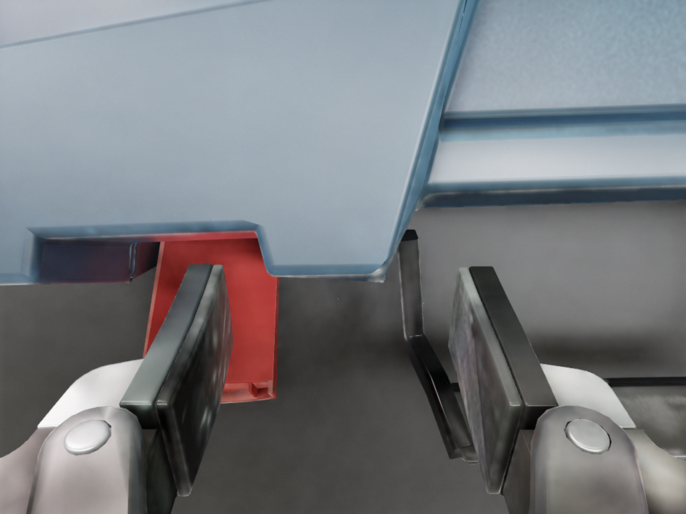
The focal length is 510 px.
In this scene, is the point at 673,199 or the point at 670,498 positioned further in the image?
the point at 673,199

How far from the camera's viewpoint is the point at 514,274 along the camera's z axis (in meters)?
0.186

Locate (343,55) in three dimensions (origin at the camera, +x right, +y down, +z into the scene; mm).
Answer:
(0, -36, 91)

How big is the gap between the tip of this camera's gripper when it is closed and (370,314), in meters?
0.080

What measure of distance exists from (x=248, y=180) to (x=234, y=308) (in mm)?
60

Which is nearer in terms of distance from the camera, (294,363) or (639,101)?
(639,101)

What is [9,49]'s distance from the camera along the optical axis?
91 mm

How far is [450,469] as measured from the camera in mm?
192

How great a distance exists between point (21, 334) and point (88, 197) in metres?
0.126

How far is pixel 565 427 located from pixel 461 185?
53mm

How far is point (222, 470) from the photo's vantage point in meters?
0.193

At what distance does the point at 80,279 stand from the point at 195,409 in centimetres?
5.2

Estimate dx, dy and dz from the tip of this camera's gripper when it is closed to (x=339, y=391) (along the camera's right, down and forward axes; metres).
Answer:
(-0.001, 0.042, 0.081)

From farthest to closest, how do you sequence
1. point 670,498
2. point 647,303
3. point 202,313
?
point 647,303
point 202,313
point 670,498

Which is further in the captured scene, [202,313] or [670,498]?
[202,313]

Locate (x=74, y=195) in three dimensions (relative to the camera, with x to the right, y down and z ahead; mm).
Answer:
(-50, -11, 95)

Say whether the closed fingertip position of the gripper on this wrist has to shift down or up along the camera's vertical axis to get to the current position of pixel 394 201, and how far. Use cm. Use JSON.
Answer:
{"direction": "up", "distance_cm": 2.0}

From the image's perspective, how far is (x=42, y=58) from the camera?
0.299 ft

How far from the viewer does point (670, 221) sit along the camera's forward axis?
18.4 cm

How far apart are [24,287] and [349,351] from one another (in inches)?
4.84

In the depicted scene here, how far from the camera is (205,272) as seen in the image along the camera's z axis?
9.8 centimetres

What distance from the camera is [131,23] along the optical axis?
0.090 metres

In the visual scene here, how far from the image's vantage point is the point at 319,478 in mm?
193

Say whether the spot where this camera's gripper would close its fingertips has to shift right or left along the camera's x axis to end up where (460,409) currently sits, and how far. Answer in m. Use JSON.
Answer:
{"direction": "right", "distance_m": 0.030}

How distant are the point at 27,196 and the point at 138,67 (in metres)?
0.032

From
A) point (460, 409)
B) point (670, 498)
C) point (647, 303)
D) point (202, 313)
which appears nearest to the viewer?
point (670, 498)

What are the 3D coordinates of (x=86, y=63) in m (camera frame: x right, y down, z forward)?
(-0.046, -0.035, 0.091)
